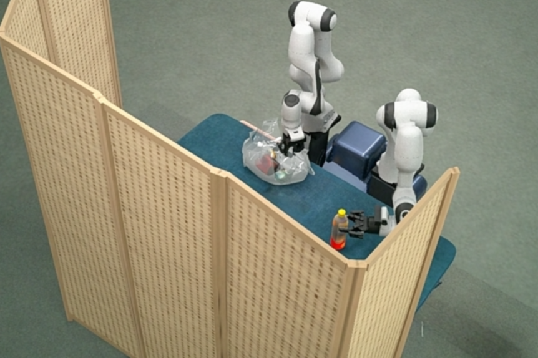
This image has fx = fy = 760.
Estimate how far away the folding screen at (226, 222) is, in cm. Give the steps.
Real size ~ 164.3 cm
Edges: (13, 97), (409, 330)
Size in the image = sqrt((409 - 13)**2 + (330 - 97)**2) = 459 px
Distance = focal length * real size / size in the image = 760 * 164.3 / 459 = 272.0 cm
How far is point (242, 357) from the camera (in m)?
2.770
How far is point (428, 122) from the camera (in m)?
2.960
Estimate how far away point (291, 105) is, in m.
3.310
